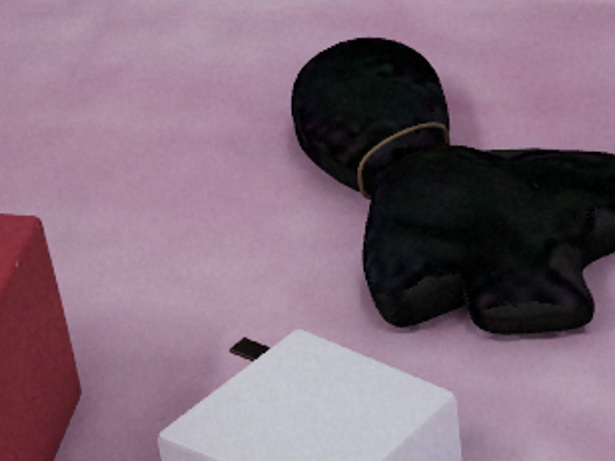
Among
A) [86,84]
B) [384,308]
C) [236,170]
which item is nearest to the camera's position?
[384,308]

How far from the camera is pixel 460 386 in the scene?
1.835 feet

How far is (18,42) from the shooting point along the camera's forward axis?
0.74m

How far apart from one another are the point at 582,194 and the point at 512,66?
10.5 centimetres

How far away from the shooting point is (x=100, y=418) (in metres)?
0.56

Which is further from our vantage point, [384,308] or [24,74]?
[24,74]

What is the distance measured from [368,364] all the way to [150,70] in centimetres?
21.7

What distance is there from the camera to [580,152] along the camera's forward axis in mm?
622

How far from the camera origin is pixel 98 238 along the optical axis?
0.64 metres

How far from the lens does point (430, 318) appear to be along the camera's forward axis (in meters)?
0.58

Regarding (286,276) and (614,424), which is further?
(286,276)

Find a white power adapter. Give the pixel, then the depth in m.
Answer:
(288,442), 0.507 m

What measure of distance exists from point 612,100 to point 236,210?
121mm

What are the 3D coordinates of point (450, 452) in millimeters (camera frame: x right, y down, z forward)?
(34, 52, 520)

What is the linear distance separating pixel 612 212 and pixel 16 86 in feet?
0.72

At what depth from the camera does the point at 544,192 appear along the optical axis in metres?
0.61

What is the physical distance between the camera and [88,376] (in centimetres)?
58.1

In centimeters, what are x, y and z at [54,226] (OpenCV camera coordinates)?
(-7.4, -0.1, 64.4)
